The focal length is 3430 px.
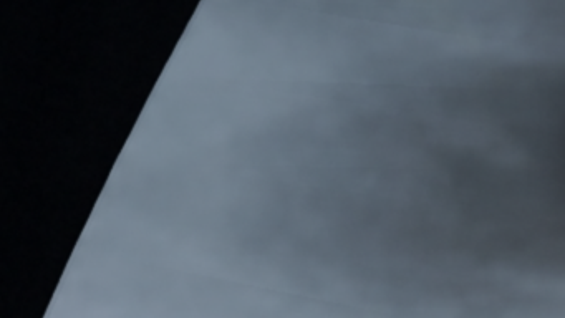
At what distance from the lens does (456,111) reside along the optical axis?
1.369 ft

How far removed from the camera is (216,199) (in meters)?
0.405

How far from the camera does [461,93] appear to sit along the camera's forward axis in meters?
0.420

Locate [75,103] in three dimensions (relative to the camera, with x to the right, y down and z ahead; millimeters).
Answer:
(-99, -27, 1650)

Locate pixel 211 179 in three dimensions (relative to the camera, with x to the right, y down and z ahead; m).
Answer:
(-0.008, 0.002, 0.408)

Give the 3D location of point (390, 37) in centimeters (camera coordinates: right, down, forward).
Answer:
(1.4, -1.5, 43.1)

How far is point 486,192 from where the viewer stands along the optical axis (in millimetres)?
403

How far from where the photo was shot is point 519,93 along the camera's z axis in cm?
42.0

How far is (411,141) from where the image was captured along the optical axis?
413 mm

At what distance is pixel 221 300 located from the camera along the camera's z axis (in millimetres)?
389

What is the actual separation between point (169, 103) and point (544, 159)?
47 millimetres

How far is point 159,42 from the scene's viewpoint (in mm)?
1690

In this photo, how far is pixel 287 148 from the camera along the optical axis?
0.413 m
